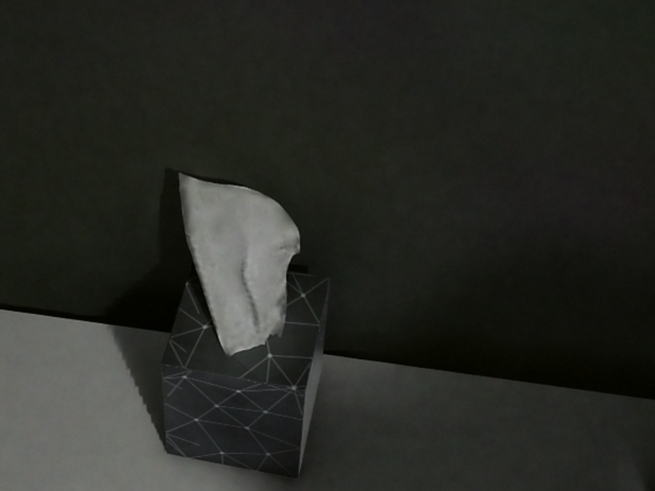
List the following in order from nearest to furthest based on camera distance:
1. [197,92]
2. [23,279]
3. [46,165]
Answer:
[197,92] → [46,165] → [23,279]

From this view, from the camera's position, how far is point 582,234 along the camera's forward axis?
39.85 inches

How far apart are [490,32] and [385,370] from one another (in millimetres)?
353

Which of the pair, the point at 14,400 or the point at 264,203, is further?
the point at 14,400

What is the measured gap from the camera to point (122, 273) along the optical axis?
1.12 meters

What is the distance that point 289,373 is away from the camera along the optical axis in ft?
3.17

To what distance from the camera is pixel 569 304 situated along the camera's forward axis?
107.6cm

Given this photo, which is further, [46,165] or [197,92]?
[46,165]

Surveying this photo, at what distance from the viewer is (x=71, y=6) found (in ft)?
2.98

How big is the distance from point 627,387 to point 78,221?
48.2 cm

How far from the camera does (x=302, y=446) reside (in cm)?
103.9

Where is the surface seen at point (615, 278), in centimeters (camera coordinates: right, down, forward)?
(22.1, 2.5, 104.4)

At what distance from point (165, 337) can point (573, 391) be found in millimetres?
345

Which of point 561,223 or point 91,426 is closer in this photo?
point 561,223

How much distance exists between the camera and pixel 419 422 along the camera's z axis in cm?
109.5

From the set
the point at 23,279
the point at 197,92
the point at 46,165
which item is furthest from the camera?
the point at 23,279

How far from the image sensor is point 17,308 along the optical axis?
118.2 cm

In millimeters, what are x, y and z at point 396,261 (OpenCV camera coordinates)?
(55, 13, 1064)

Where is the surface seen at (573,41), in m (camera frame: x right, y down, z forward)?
(0.159, -0.132, 0.875)

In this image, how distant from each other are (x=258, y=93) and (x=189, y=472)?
1.021 ft

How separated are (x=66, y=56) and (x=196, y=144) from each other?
118mm

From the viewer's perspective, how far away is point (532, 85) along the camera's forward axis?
0.91 m

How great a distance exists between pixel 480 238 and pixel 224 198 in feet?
0.66
